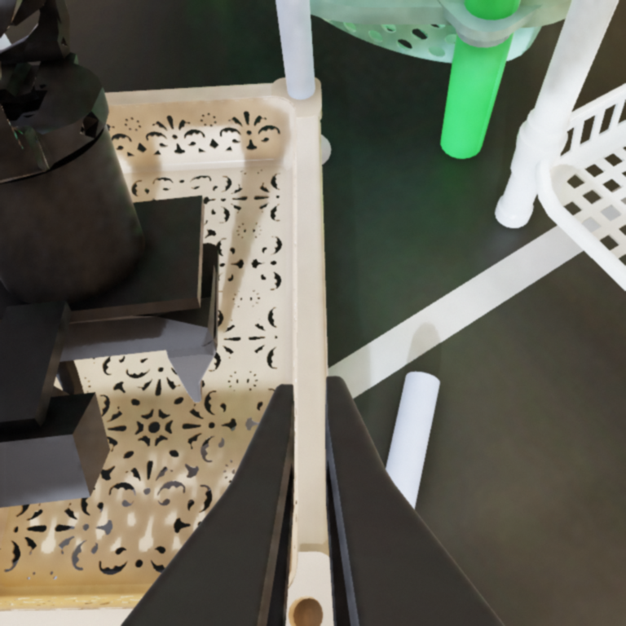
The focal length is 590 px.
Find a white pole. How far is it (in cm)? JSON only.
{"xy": [405, 456], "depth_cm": 30.1}
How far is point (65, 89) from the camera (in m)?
0.199
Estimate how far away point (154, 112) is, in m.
0.382
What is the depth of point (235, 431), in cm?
32.6
